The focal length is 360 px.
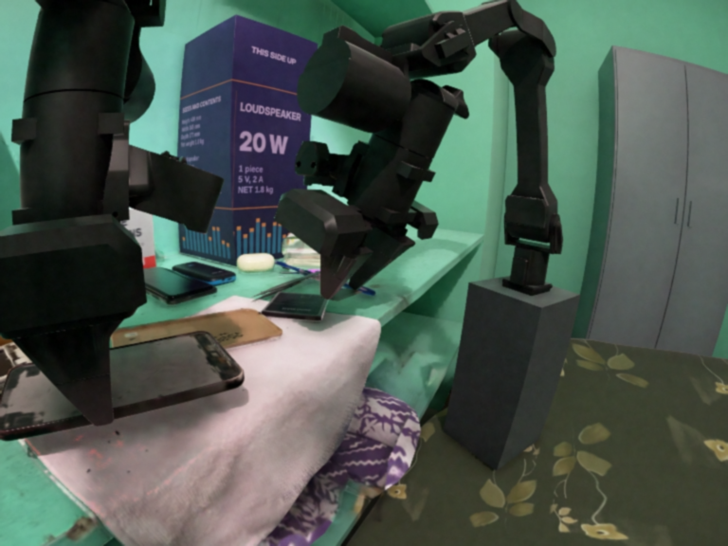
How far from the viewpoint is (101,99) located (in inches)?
4.73

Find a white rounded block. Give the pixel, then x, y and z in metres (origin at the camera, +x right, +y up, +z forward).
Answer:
(263,260), at (-0.152, 0.019, 0.532)

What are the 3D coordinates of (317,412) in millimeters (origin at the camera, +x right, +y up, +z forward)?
(-38, -112, 272)

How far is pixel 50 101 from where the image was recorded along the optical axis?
101 millimetres

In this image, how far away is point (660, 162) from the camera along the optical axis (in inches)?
54.54

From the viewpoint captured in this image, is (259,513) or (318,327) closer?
(259,513)

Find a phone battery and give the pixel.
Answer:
[280, 309]

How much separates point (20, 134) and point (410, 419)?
689 millimetres

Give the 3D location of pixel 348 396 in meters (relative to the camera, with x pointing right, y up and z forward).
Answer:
(-0.014, -0.114, 0.319)

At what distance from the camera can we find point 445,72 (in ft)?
0.861

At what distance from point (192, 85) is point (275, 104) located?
16.7 cm

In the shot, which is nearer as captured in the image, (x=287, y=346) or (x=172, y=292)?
(x=287, y=346)

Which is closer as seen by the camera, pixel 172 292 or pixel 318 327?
pixel 318 327

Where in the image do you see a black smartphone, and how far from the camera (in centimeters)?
(176, 290), 39.6 centimeters

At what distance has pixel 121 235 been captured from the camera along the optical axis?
92mm

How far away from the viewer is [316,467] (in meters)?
0.290

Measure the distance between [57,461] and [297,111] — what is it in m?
0.619

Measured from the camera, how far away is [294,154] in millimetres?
619

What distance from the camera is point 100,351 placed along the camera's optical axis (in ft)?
0.386

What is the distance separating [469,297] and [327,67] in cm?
44.4
